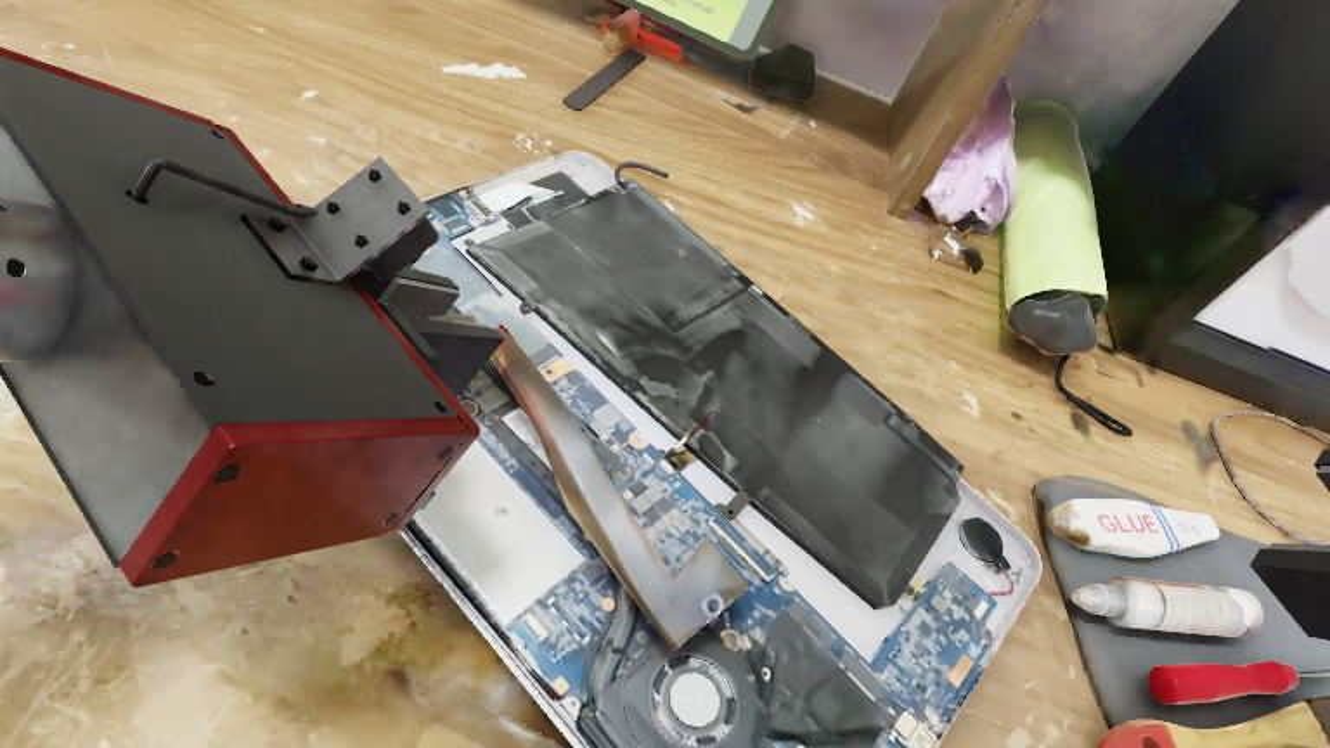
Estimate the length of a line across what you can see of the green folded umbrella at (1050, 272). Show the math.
Actual size ≈ 6.1 cm
Edge pixels: (1004, 280), (1102, 264)
Size in the image = √((1102 − 1004)² + (280 − 264)²) = 99 px
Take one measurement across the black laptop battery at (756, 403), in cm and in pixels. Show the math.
Actual size ≈ 25.4 cm
Edge pixels: (561, 209), (919, 566)
Size in the image = √((919 − 561)² + (566 − 209)²) = 506 px
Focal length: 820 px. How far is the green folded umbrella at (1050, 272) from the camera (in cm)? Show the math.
Depth = focal length × actual size / size in the image = 820 × 6.1 / 99 = 50.5 cm
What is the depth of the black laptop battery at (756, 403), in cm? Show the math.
Depth = focal length × actual size / size in the image = 820 × 25.4 / 506 = 41.2 cm
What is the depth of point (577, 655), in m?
0.30
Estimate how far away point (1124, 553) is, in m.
0.41
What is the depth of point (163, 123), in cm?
25.0
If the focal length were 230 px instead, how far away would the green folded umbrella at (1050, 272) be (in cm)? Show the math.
Depth = focal length × actual size / size in the image = 230 × 6.1 / 99 = 14.2 cm
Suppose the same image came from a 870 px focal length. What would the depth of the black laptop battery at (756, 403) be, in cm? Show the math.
Depth = focal length × actual size / size in the image = 870 × 25.4 / 506 = 43.7 cm
